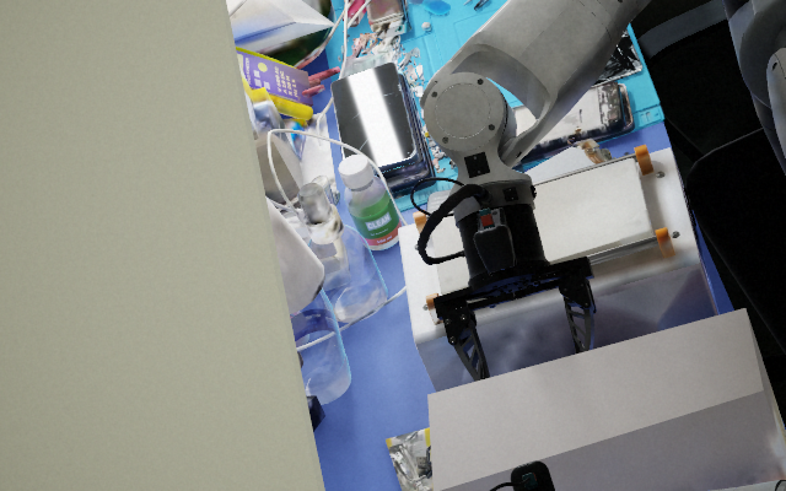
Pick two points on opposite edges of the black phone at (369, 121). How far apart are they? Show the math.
Real size ≈ 7.9 cm
Endpoints: (337, 129), (407, 112)
Apparent size = √((407 − 337)² + (129 − 112)²) = 72 px
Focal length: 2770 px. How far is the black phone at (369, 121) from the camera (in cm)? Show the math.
Distance = focal length × real size ÷ apparent size = 2770 × 7.9 ÷ 72 = 303.9 cm
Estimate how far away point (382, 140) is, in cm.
299.5
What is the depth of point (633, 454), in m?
2.356
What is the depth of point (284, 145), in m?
3.018
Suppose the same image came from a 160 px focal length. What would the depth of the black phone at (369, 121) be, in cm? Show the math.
Distance = focal length × real size ÷ apparent size = 160 × 7.9 ÷ 72 = 17.6 cm
